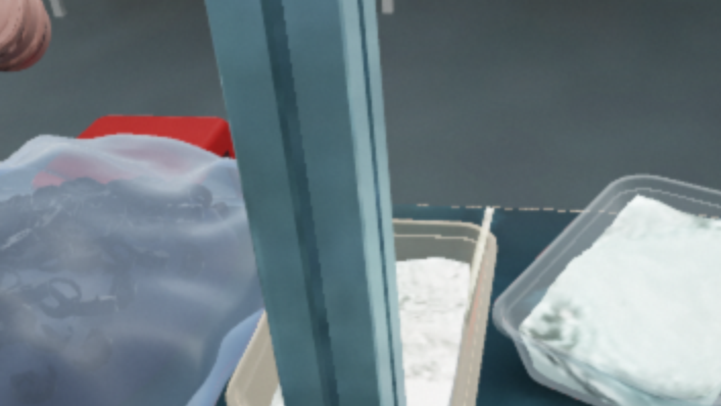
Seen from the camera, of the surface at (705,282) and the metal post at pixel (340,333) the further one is the surface at (705,282).
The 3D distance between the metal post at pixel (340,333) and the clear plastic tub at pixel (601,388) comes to 21.7 cm.
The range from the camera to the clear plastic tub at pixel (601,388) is 45.1 cm.
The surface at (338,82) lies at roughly 24.4 cm from the camera.
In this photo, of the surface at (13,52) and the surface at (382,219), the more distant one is the surface at (13,52).
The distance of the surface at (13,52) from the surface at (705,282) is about 46.8 cm.
